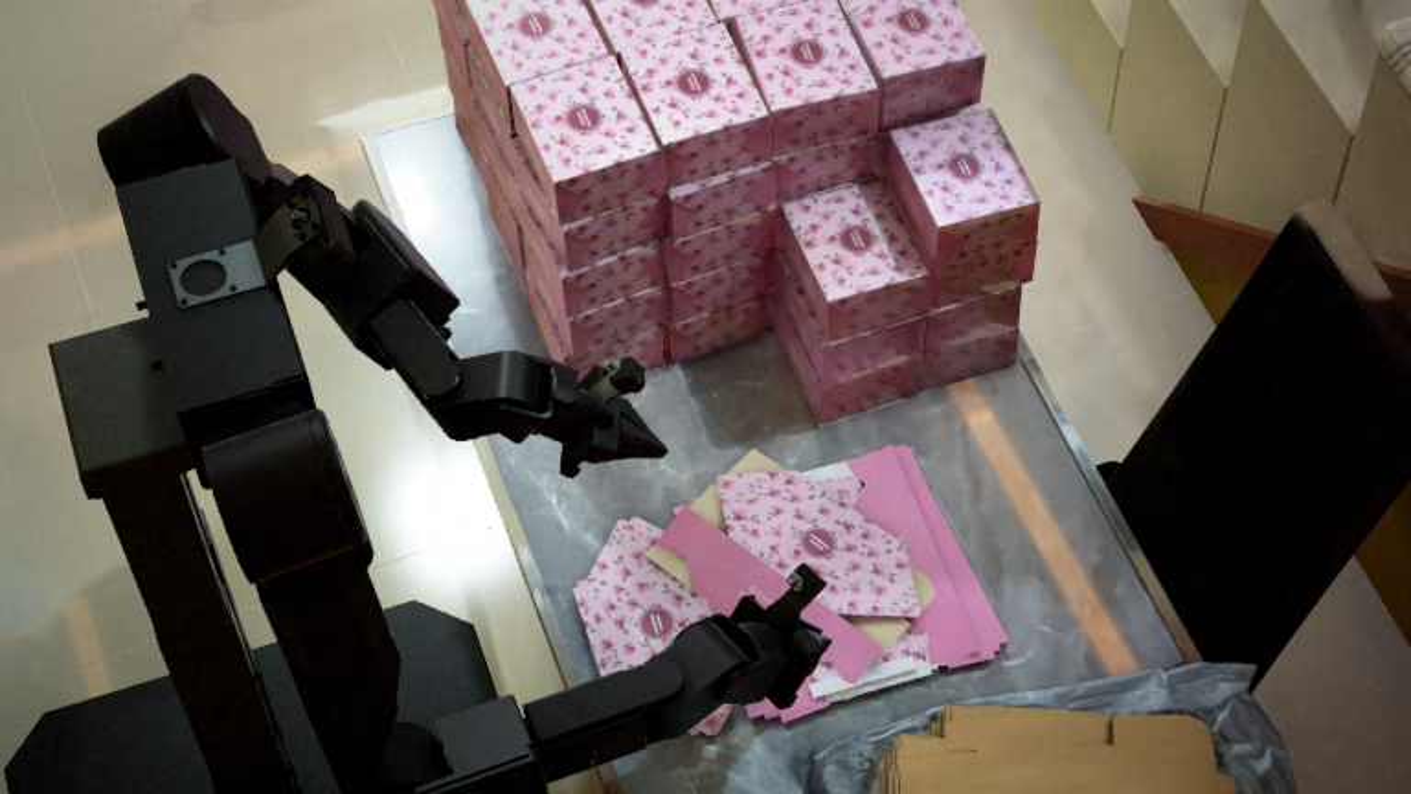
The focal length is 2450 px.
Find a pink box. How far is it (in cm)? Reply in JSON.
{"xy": [533, 45], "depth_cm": 259.3}
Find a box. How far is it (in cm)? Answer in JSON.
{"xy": [798, 182], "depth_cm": 262.4}
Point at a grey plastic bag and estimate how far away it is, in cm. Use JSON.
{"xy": [1263, 758], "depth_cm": 246.1}
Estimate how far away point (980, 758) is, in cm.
245.9
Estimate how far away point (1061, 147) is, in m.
3.927
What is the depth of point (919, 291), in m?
2.595
